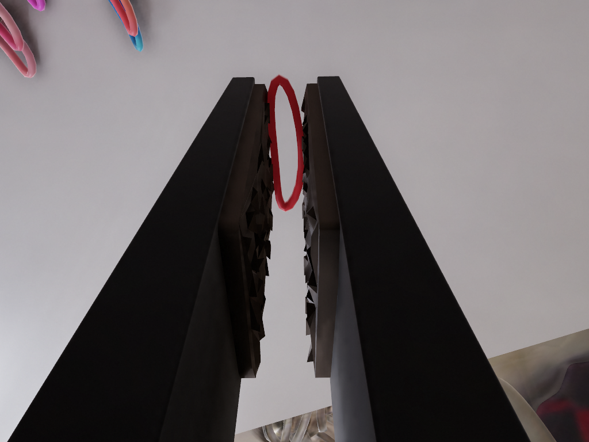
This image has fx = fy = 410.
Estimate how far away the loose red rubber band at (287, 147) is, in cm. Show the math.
True size ≈ 2.7 cm
Edge pixels: (280, 74), (293, 207)
Apparent size = √((293 - 280)² + (207 - 74)²) = 134 px
Depth = focal length · true size / apparent size = 410 · 2.7 / 134 = 8.3 cm
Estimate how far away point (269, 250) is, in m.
0.068
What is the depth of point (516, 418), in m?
0.022
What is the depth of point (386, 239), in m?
0.035
